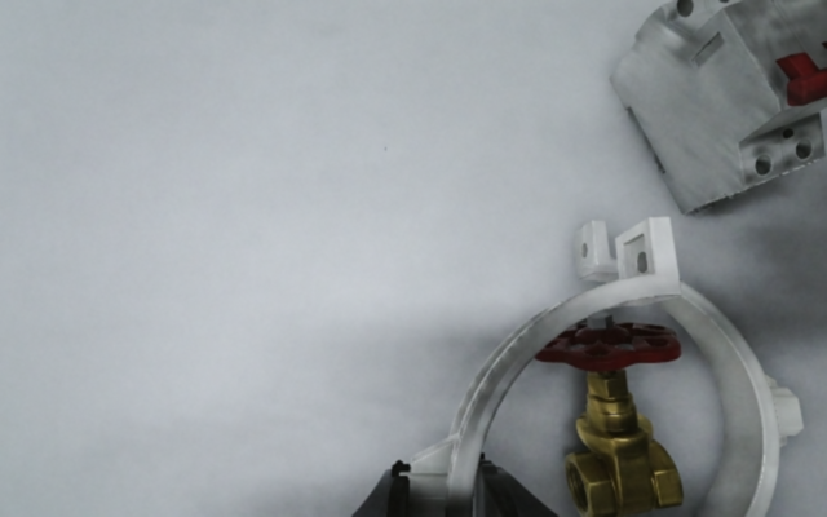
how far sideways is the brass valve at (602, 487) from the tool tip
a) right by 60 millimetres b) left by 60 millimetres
a
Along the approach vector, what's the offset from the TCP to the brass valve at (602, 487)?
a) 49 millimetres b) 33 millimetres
b
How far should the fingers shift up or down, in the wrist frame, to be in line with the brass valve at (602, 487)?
Down by 20 millimetres
